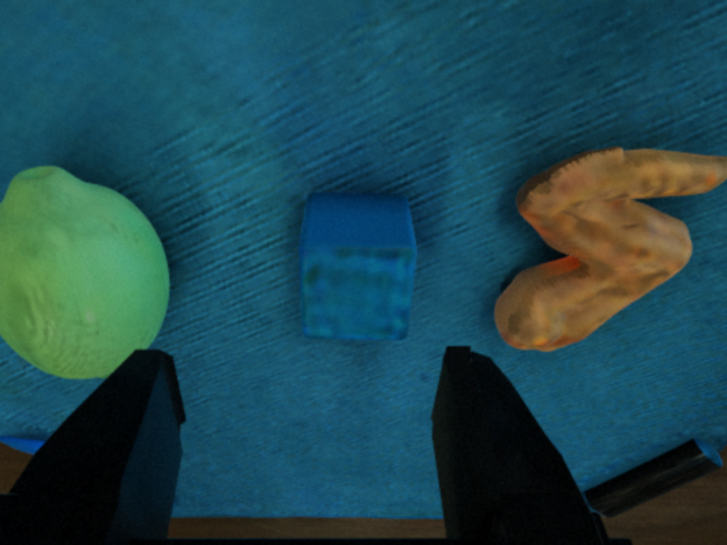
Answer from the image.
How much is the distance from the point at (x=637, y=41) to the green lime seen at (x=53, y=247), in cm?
14.3 centimetres
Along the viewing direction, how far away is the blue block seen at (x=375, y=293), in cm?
13.5 centimetres
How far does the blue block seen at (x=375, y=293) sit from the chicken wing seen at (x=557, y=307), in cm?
5.6 centimetres
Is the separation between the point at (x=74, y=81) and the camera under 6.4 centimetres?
no
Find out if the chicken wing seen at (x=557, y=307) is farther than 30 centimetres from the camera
no
